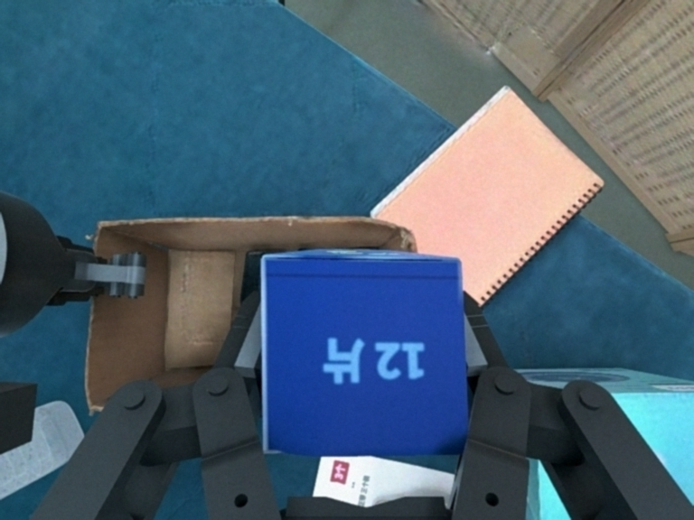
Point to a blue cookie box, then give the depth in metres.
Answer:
(381, 327), 0.105 metres

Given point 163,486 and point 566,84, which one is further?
point 566,84

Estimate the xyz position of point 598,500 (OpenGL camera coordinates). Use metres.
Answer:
(0.059, -0.056, -0.110)

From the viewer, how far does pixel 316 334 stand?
4.12 inches

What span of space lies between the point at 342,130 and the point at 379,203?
0.298 feet

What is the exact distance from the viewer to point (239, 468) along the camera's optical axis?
3.58 inches

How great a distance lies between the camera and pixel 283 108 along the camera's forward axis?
50.5 cm

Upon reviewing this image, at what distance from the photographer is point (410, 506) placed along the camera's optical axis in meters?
0.092

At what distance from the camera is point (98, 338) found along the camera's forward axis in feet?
1.122

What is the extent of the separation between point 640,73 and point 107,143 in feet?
3.286

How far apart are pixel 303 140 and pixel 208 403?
426 mm

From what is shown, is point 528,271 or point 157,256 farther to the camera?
point 528,271

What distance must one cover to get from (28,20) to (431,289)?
1.955 feet

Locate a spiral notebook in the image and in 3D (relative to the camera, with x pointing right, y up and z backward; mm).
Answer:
(473,183), at (133, 80, -496)

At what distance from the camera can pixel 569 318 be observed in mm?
495

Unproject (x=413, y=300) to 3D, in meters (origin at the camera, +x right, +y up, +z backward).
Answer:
(0.015, -0.009, -0.106)

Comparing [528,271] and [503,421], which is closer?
[503,421]

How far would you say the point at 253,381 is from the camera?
0.118 m

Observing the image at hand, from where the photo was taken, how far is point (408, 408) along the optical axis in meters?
0.103
